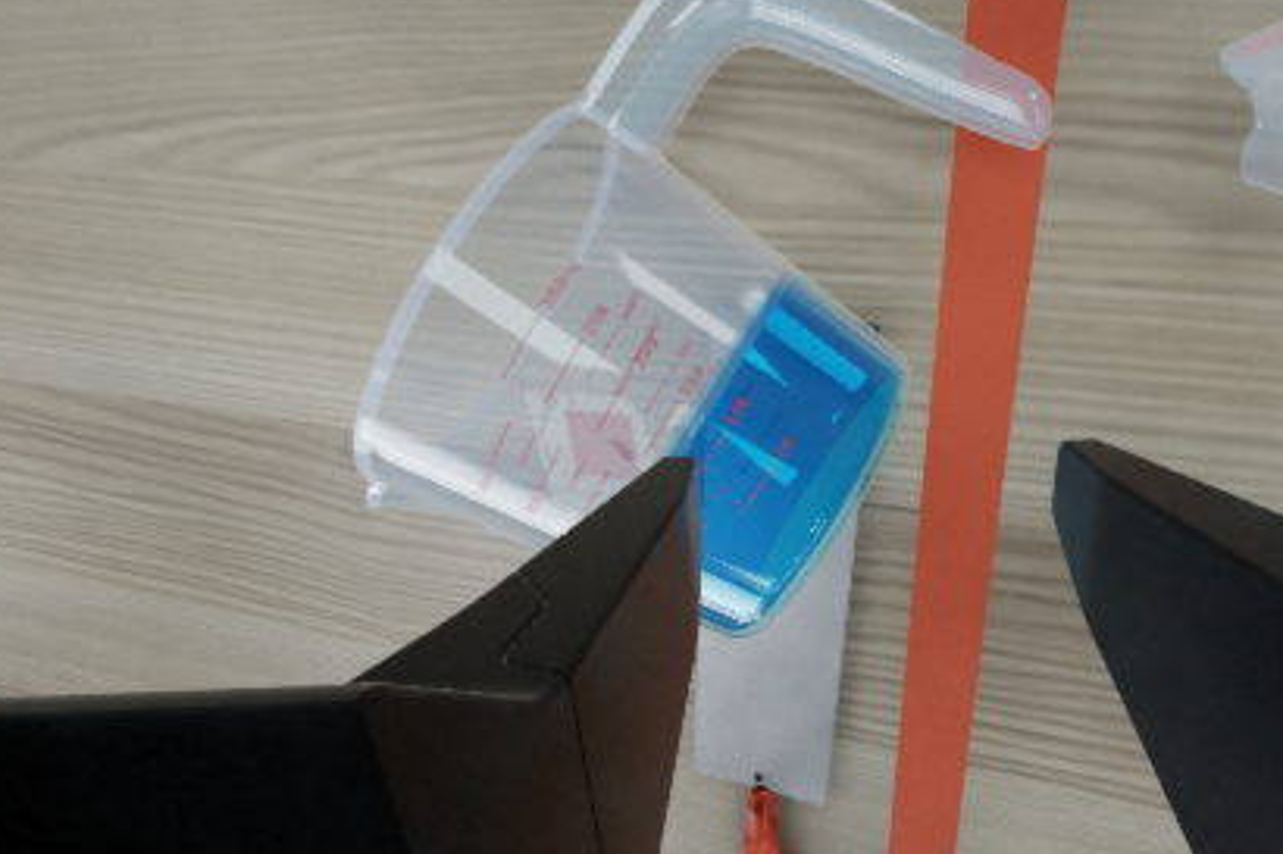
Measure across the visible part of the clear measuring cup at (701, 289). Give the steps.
Physical size: about 8.7 cm
Opposite edges: (482, 178), (909, 394)
Size in pixels = sqrt((909 - 482)^2 + (394 - 178)^2) = 479 px
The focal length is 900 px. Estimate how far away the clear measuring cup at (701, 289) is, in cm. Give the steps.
Depth = focal length * physical size / size in pixels = 900 * 8.7 / 479 = 16.3 cm
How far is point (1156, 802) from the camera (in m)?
0.248
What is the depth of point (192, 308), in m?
0.284
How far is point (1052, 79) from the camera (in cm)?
19.1
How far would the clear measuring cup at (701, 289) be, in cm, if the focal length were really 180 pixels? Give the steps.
Depth = focal length * physical size / size in pixels = 180 * 8.7 / 479 = 3.3 cm
